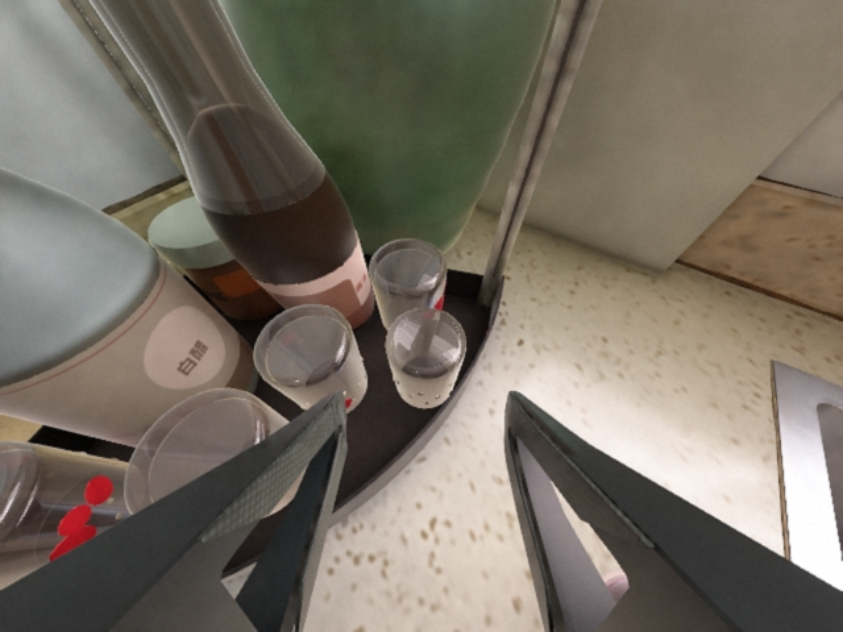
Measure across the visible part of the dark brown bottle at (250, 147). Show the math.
Physical size ≈ 4.2 cm
Opposite edges: (191, 185), (289, 123)
Apparent size = √((289 − 191)² + (185 − 123)²) = 116 px
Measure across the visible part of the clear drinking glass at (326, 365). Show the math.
Physical size ≈ 7.7 cm
Opposite edges: (270, 322), (364, 394)
Apparent size = √((364 − 270)² + (394 − 322)²) = 118 px
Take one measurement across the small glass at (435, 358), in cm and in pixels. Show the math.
Physical size ≈ 4.0 cm
Opposite edges: (388, 358), (463, 358)
Apparent size = 463 − 388 = 75 px
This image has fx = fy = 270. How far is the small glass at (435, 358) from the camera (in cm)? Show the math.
Depth = focal length × physical size / apparent size = 270 × 4.0 / 75 = 14.4 cm
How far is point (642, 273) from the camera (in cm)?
28.3
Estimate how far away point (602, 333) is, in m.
0.239
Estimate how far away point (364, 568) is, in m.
0.150
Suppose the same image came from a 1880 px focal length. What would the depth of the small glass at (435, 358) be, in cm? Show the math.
Depth = focal length × physical size / apparent size = 1880 × 4.0 / 75 = 100.3 cm
